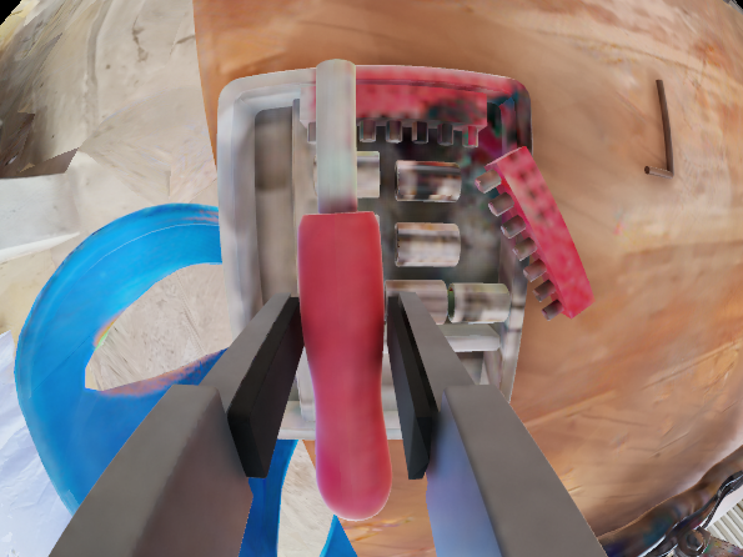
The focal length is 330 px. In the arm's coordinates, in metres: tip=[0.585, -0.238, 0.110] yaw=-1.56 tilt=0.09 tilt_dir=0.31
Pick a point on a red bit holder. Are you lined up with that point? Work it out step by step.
Red bit holder: at (555, 251)
Spot straight below the gripper: (352, 286)
Offset right in the image ≈ 0.070 m
Offset up in the image ≈ 0.016 m
Image right, in the arm's axes = (cos(yaw), sin(yaw)) = (cos(-1.56), sin(-1.56)) = (0.011, -1.000)
Image up, in the arm's axes = (-sin(yaw), cos(yaw)) = (1.000, 0.011)
Move = offset right × image right + offset up × image up = 0.070 × (0.011, -1.000) + 0.016 × (1.000, 0.011) = (0.017, -0.070) m
New position = tip + move = (0.585, -0.238) + (0.017, -0.070) = (0.602, -0.308) m
Length of the move = √(0.017² + (-0.070)²) = 0.072 m
Lined up (within 0.02 m)? 0.072 ≥ 0.02, so no
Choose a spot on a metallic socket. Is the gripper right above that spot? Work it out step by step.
Metallic socket: at (486, 296)
Spot straight below the gripper: (352, 286)
Offset right in the image ≈ 0.049 m
Offset up in the image ≈ -0.004 m
Image right, in the arm's axes = (cos(yaw), sin(yaw)) = (cos(-1.56), sin(-1.56)) = (0.011, -1.000)
Image up, in the arm's axes = (-sin(yaw), cos(yaw)) = (1.000, 0.011)
Move = offset right × image right + offset up × image up = 0.049 × (0.011, -1.000) + (-0.004) × (1.000, 0.011) = (-0.003, -0.049) m
New position = tip + move = (0.585, -0.238) + (-0.003, -0.049) = (0.582, -0.287) m
Length of the move = √((-0.003)² + (-0.049)²) = 0.049 m
Lined up (within 0.02 m)? 0.049 ≥ 0.02, so no
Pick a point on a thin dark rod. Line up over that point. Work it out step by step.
Thin dark rod: at (659, 86)
Spot straight below the gripper: (352, 286)
Offset right in the image ≈ 0.167 m
Offset up in the image ≈ 0.119 m
Image right, in the arm's axes = (cos(yaw), sin(yaw)) = (cos(-1.56), sin(-1.56)) = (0.011, -1.000)
Image up, in the arm's axes = (-sin(yaw), cos(yaw)) = (1.000, 0.011)
Move = offset right × image right + offset up × image up = 0.167 × (0.011, -1.000) + 0.119 × (1.000, 0.011) = (0.121, -0.166) m
New position = tip + move = (0.585, -0.238) + (0.121, -0.166) = (0.706, -0.404) m
Length of the move = √(0.121² + (-0.166)²) = 0.205 m
Lined up to begin with (within 0.02 m)? 0.205 ≥ 0.02, so no
